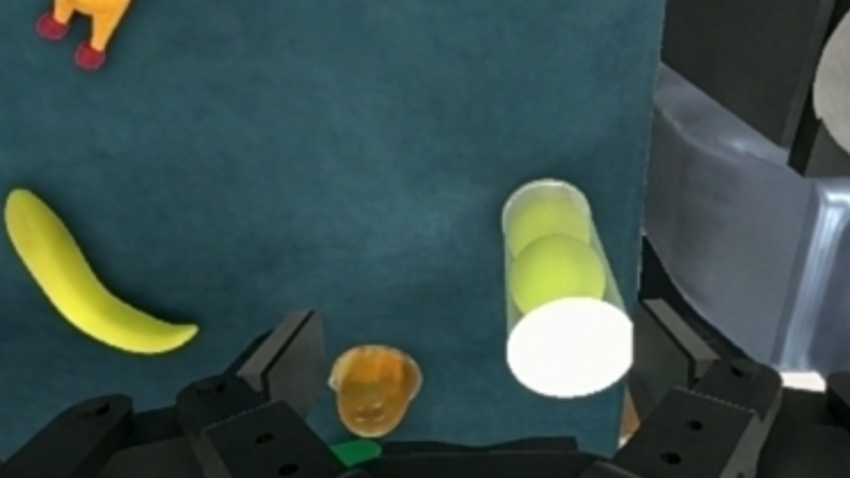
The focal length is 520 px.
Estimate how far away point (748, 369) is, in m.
0.096
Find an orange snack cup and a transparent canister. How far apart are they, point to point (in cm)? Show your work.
Orange snack cup: at (364, 410), depth ≈ 47.5 cm
Transparent canister: at (551, 257), depth ≈ 31.9 cm
Difference in the image plane ≈ 21.3 cm
Depth difference = 47.5 - 31.9 = 15.6 cm
Total distance = sqrt(difference in the image plane^2 + depth difference^2) = sqrt(21.3^2 + 15.6^2) = 26.4 cm
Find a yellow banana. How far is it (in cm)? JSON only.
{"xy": [37, 229], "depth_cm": 41.4}
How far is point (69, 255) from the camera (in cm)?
43.3
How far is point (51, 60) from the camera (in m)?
0.378
